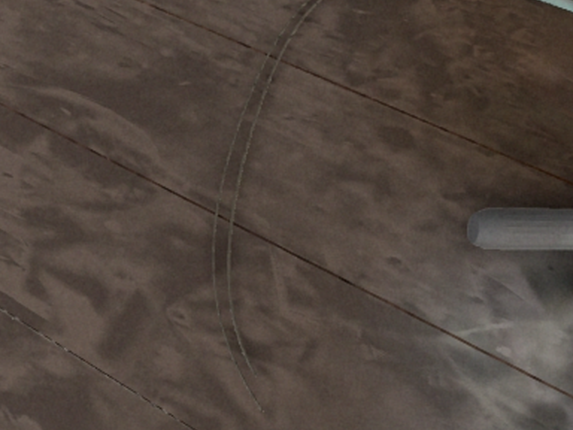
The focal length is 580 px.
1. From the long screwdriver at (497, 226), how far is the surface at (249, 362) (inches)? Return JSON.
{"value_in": 8.2}
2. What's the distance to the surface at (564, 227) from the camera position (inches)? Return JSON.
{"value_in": 18.7}
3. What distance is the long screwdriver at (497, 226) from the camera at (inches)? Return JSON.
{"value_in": 18.6}
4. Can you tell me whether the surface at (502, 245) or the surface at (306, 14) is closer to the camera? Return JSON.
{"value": "surface at (502, 245)"}
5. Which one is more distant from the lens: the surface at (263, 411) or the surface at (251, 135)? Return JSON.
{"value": "surface at (251, 135)"}
